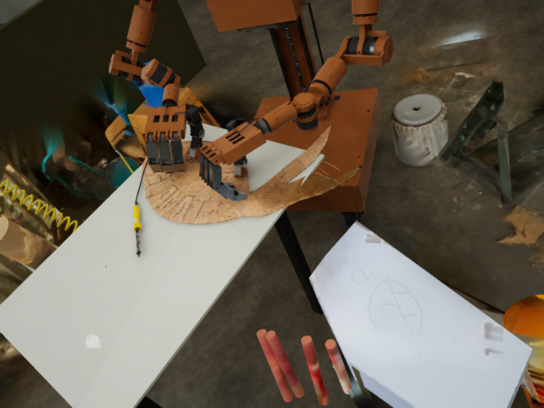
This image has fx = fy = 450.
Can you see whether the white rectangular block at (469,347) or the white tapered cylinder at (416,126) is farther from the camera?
The white tapered cylinder
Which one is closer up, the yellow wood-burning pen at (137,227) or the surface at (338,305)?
The surface at (338,305)
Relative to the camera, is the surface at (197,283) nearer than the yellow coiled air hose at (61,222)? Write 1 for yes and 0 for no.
1
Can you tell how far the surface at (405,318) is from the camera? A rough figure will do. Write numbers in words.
One hundred three centimetres
